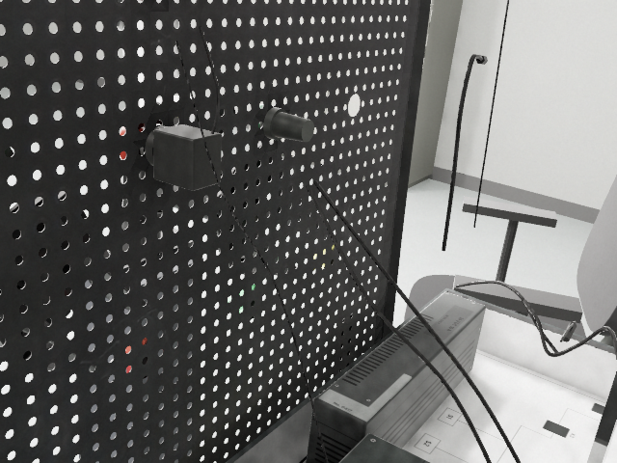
farther from camera: the spot at pixel <343, 116> than the spot at pixel <212, 176>? Yes or no?
yes
Please report the distance between the lens and the spot at pixel <389, 203>. I need it in cm.
78.6 cm
depth from camera for the spot at pixel <17, 311>
I need it in cm.
40.9 cm
What distance separates the spot at pixel <24, 145> from the spot at pixel <76, 228> (cm)?
6.6 cm
Please report the distance between the lens and the spot at pixel <31, 271>. I need it in cm.
40.9 cm
